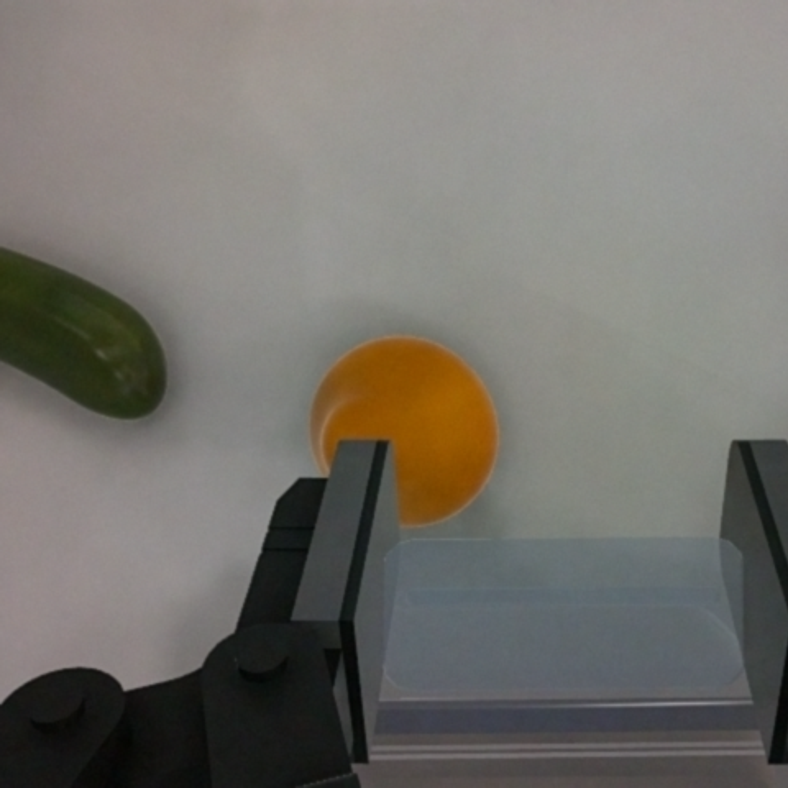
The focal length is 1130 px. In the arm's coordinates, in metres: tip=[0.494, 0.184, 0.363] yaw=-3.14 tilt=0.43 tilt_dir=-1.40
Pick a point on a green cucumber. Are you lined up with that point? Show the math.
Green cucumber: pixel (36, 317)
Where the gripper would land: (594, 339)
Gap right in the image ~ -0.201 m
Gap up in the image ~ 0.009 m
Image right, in the arm's axes = (cos(yaw), sin(yaw)) = (cos(-3.14), sin(-3.14)) = (-1.000, -0.002)
Image up, in the arm's axes = (-sin(yaw), cos(yaw)) = (0.002, -1.000)
Move = gap right * image right + gap up * image up = -0.201 * (-1.000, -0.002) + 0.009 * (0.002, -1.000) = (0.201, -0.009) m
New position = tip + move = (0.494, 0.184) + (0.201, -0.009) = (0.695, 0.175) m
Length of the move = sqrt(0.201**2 + (-0.009)**2) = 0.201 m
Lined up (within 0.02 m)? 0.201 >= 0.02, so no
